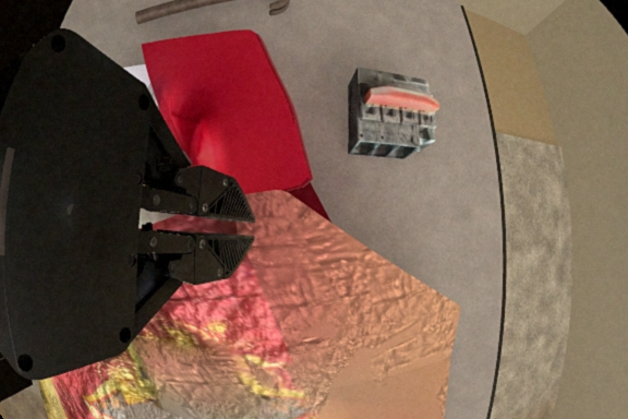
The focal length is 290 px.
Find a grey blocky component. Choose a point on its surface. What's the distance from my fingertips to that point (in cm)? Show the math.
Where the fingertips would meet: at (237, 228), depth ≈ 19.2 cm
Grey blocky component: at (382, 126), depth ≈ 32.6 cm
Forward = object depth − fingertip depth = 32.6 − 19.2 = 13.4 cm
Right of the fingertips ≈ 12.3 cm
Down from the fingertips ≈ -9.2 cm
Straight-line distance = √(forward² + right² + down²) = √(13.4² + 12.3² + (-9.2)²) = 20.4 cm
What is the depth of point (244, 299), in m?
0.218
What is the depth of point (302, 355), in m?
0.244
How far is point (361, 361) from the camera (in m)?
0.264
